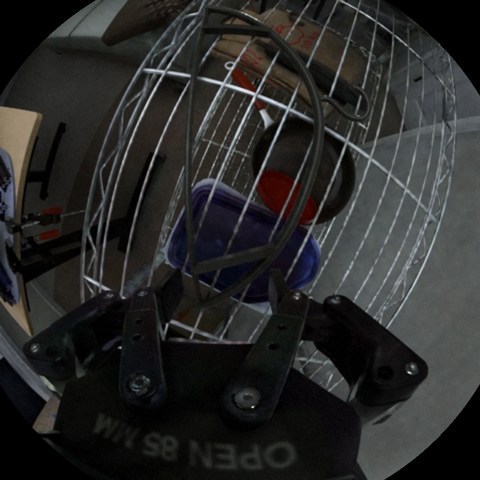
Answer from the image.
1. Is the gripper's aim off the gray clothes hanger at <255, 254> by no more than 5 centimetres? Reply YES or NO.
YES
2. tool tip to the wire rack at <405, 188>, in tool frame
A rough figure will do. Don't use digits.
Right: nineteen centimetres, up: eight centimetres and forward: three centimetres
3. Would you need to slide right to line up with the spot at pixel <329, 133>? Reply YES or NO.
YES
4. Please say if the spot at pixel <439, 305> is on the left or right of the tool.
Right
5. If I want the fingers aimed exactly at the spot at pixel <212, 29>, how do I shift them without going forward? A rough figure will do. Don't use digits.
Left: two centimetres and up: twenty-three centimetres
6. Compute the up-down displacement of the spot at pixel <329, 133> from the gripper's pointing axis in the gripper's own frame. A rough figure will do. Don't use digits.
Up: twelve centimetres
